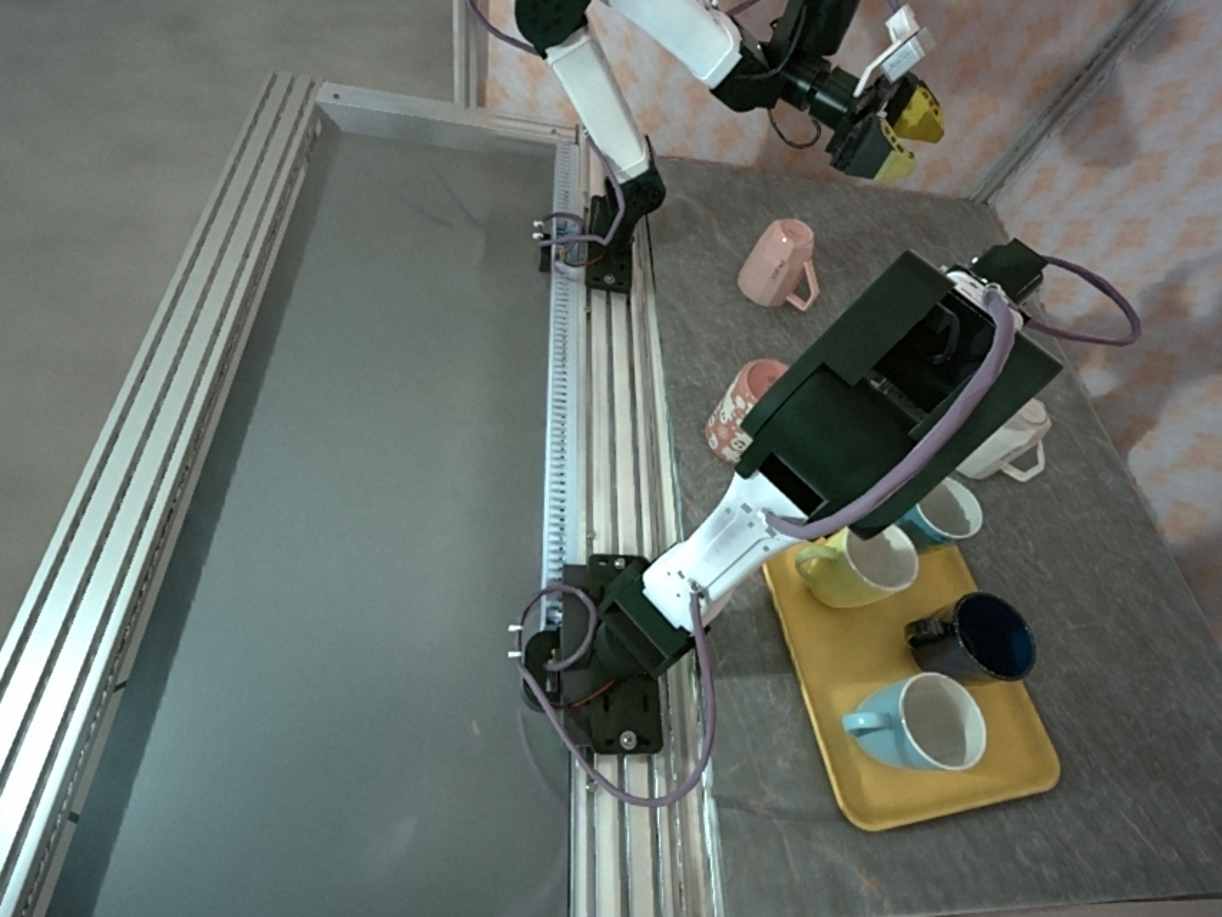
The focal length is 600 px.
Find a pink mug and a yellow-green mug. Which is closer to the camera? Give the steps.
Pink mug: at (770, 261), depth: about 87.7 cm
Yellow-green mug: at (883, 576), depth: about 67.2 cm
Compare the depths: 67.2 < 87.7
Answer: yellow-green mug
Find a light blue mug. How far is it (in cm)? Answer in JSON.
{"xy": [936, 702], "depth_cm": 60.0}
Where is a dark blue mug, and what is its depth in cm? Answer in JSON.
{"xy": [986, 631], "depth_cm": 67.6}
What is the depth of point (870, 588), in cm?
61.1
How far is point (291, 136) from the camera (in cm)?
95.5
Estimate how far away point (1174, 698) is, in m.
0.722
